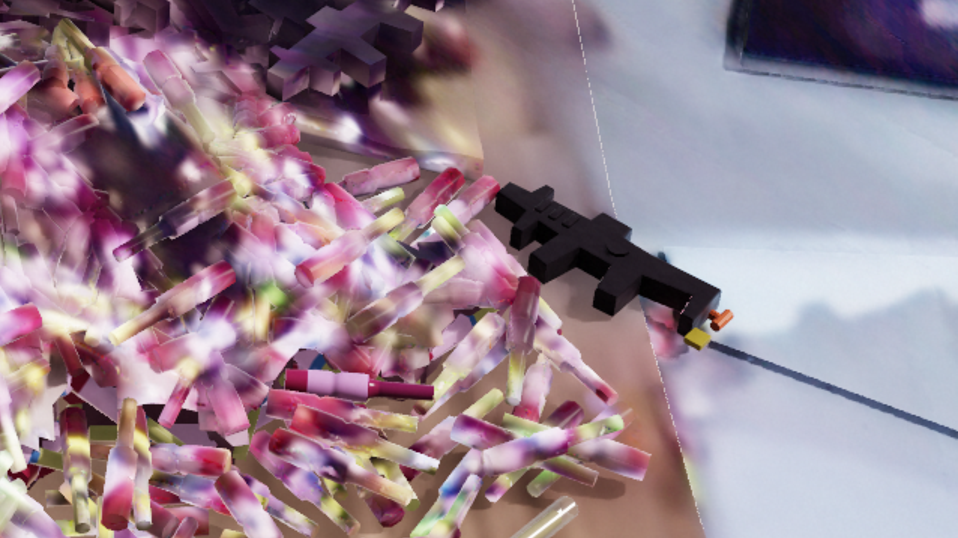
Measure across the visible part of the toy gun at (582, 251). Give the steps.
True size ≈ 11.0 cm
Endpoints: (494, 209), (726, 322)
Apparent size = √((726 − 494)² + (322 − 209)²) = 258 px
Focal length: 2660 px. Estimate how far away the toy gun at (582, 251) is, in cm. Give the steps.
Depth = focal length × true size / apparent size = 2660 × 11.0 / 258 = 113.4 cm
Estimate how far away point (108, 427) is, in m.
0.998
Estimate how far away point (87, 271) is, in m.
1.005
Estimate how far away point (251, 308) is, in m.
1.006
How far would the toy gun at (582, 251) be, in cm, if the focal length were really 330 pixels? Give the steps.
Depth = focal length × true size / apparent size = 330 × 11.0 / 258 = 14.1 cm
